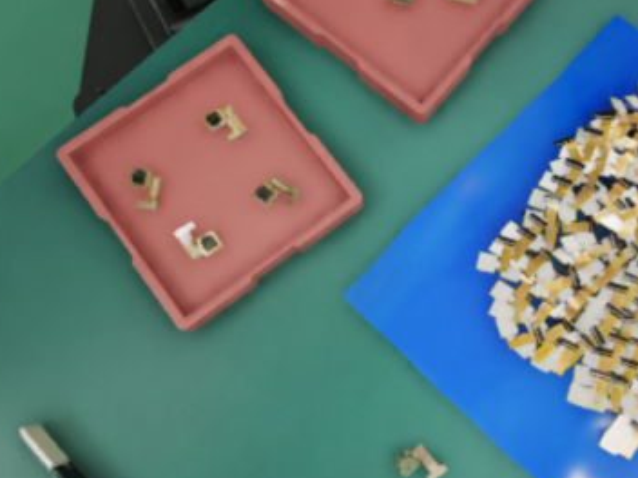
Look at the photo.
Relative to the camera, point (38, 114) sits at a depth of 1153mm.
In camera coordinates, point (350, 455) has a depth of 183mm.
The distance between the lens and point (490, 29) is 218mm.
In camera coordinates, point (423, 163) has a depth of 215mm.
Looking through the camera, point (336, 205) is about 209mm away.
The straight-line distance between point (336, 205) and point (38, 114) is 1154mm.
